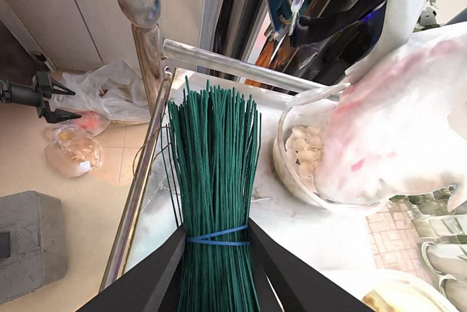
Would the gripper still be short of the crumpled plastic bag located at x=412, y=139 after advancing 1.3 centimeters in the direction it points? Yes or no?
yes
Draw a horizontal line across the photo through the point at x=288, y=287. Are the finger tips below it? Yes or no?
no
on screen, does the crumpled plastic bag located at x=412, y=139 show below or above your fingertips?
above
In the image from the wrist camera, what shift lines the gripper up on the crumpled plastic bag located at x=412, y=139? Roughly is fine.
right by 14 centimeters; up by 5 centimeters
